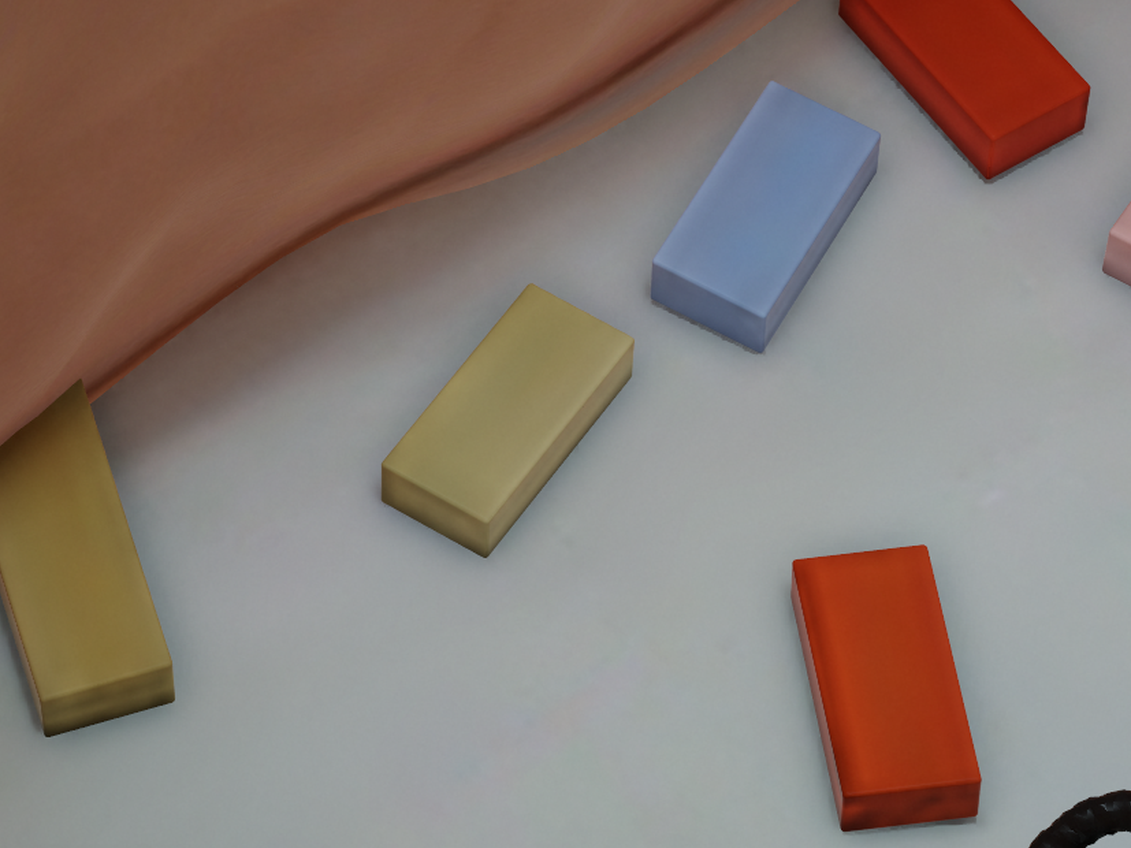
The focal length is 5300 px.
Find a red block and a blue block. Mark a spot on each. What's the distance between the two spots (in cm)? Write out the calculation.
Red block: pixel (892, 717), depth ≈ 108.1 cm
Blue block: pixel (780, 212), depth ≈ 115.3 cm
Offset across the image ≈ 10.8 cm
Depth offset = 115.3 − 108.1 = 7.2 cm
Distance = √(offset across the image² + depth offset²) = √(10.8² + 7.2²) = 13.0 cm
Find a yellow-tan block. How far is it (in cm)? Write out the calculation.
Position in the image: (475, 441)
Edges: (422, 525), (590, 314)
Apparent size = √((590 − 422)² + (525 − 314)²) = 270 px
True size ≈ 6.0 cm
Distance = focal length × true size ÷ apparent size = 5300 × 6.0 ÷ 270 = 117.8 cm
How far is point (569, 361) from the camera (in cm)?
112.9
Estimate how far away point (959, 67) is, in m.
1.176
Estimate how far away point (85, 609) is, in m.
1.088
